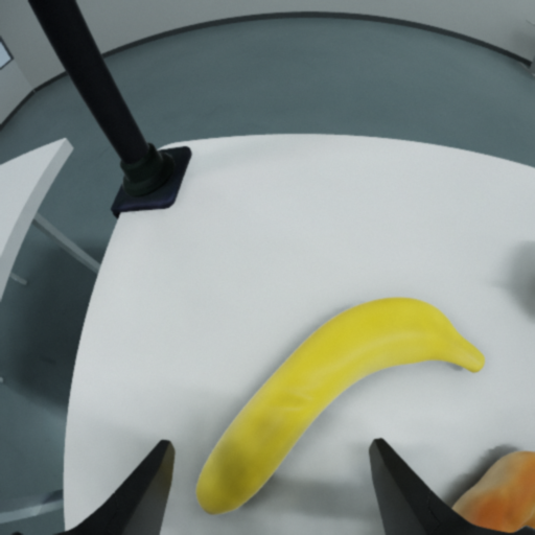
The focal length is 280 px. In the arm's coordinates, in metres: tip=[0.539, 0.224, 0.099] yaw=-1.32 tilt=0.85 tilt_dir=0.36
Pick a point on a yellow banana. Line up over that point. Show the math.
Yellow banana: at (308, 370)
Going straight down, the gripper lands at: (275, 446)
Error right in the image: about 0.016 m
Error up in the image: about 0.037 m
Image right, in the arm's axes = (cos(yaw), sin(yaw)) = (cos(-1.32), sin(-1.32)) = (0.248, -0.969)
Image up, in the arm's axes = (-sin(yaw), cos(yaw)) = (0.969, 0.248)
Move = error right * image right + error up * image up = 0.016 * (0.248, -0.969) + 0.037 * (0.969, 0.248) = (0.040, -0.006) m
Goal = tip + move = (0.539, 0.224) + (0.040, -0.006) = (0.579, 0.218) m
Length of the move = sqrt(0.040^2 + (-0.006)^2) = 0.040 m
Lined up to begin with (within 0.02 m)? 0.040 >= 0.02, so no
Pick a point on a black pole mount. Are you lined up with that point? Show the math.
Black pole mount: at (142, 177)
Going straight down, the gripper lands at: (275, 446)
Error right in the image: about -0.113 m
Error up in the image: about 0.189 m
Image right, in the arm's axes = (cos(yaw), sin(yaw)) = (cos(-1.32), sin(-1.32)) = (0.248, -0.969)
Image up, in the arm's axes = (-sin(yaw), cos(yaw)) = (0.969, 0.248)
Move = error right * image right + error up * image up = -0.113 * (0.248, -0.969) + 0.189 * (0.969, 0.248) = (0.155, 0.156) m
Goal = tip + move = (0.539, 0.224) + (0.155, 0.156) = (0.694, 0.380) m
Length of the move = sqrt(0.155^2 + 0.156^2) = 0.220 m
Lined up (within 0.02 m)? 0.220 >= 0.02, so no
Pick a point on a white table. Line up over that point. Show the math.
White table: at (22, 191)
Going straight down, the gripper lands at: (275, 446)
Error right in the image: about -0.370 m
Error up in the image: about 0.249 m
Image right, in the arm's axes = (cos(yaw), sin(yaw)) = (cos(-1.32), sin(-1.32)) = (0.248, -0.969)
Image up, in the arm's axes = (-sin(yaw), cos(yaw)) = (0.969, 0.248)
Move = error right * image right + error up * image up = -0.370 * (0.248, -0.969) + 0.249 * (0.969, 0.248) = (0.150, 0.420) m
Goal = tip + move = (0.539, 0.224) + (0.150, 0.420) = (0.689, 0.644) m
Length of the move = sqrt(0.150^2 + 0.420^2) = 0.446 m
Lined up to begin with (within 0.02 m)? 0.446 >= 0.02, so no
